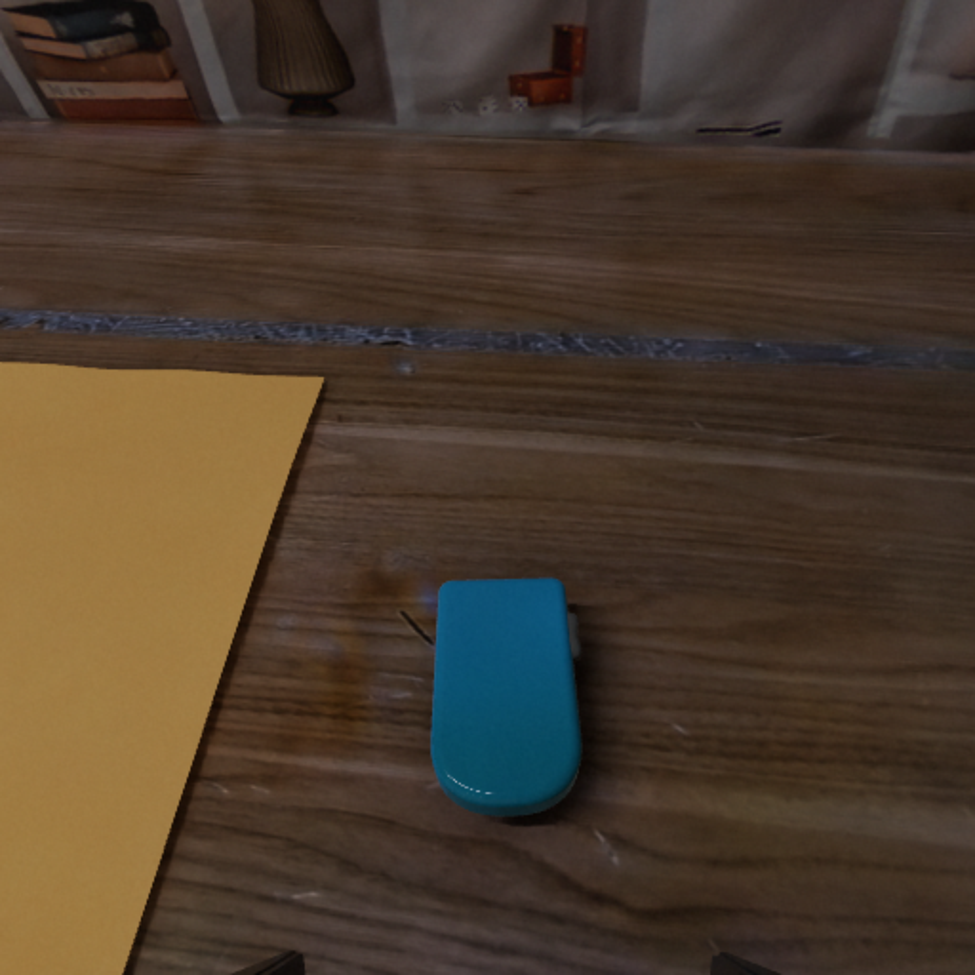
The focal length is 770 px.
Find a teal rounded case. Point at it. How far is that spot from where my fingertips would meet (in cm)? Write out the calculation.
Where the fingertips would meet: at (506, 973), depth: about 14.2 cm
Teal rounded case: at (517, 749), depth: about 26.4 cm
Ahead = object depth - fingertip depth = 26.4 - 14.2 = 12.2 cm
Right of the fingertips: about 0.7 cm
Down from the fingertips: about 0.1 cm
Total distance = sqrt(ahead^2 + right^2 + down^2) = sqrt(12.2^2 + 0.7^2 + 0.1^2) = 12.2 cm
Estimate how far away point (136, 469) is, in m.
0.394
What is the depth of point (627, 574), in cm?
34.6
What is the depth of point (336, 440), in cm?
40.6
